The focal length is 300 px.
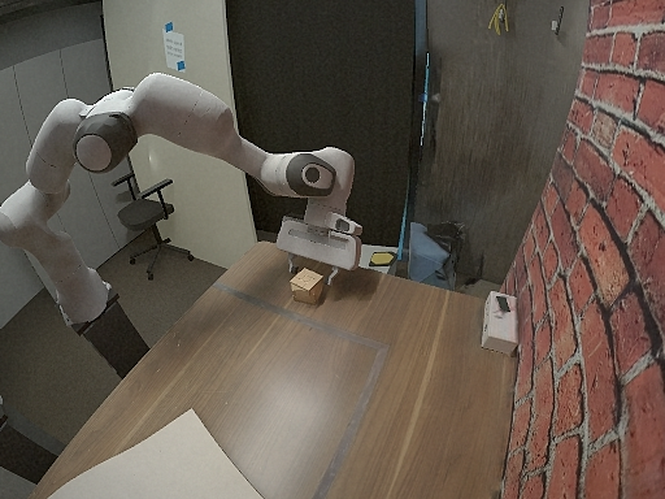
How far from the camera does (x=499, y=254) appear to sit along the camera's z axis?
179.6 centimetres

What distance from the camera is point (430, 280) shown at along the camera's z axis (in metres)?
1.721

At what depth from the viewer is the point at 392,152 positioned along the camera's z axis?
163.9 centimetres

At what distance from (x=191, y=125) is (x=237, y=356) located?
1.464ft

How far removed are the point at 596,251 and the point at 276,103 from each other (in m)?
1.831

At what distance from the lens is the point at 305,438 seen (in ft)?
1.414

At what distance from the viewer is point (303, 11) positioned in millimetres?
1284

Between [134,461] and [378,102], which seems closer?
[134,461]

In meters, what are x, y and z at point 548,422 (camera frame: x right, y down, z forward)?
(0.302, 0.242, 0.290)

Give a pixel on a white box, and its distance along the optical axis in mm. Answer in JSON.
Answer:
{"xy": [501, 334], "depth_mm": 527}

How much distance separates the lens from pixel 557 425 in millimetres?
264

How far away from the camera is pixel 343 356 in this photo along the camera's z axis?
566 mm

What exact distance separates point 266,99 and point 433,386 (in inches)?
72.05

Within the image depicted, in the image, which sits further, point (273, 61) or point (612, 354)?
point (273, 61)

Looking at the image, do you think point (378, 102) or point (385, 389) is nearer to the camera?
point (385, 389)

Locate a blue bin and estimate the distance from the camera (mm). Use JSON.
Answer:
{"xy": [431, 259], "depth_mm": 1587}

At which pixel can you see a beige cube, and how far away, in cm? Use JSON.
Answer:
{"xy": [304, 294], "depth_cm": 65.9}

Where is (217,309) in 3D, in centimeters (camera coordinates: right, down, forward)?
(-27.4, 14.4, 66.8)

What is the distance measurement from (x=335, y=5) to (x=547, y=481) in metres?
1.849

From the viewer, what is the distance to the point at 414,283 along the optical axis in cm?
72.6
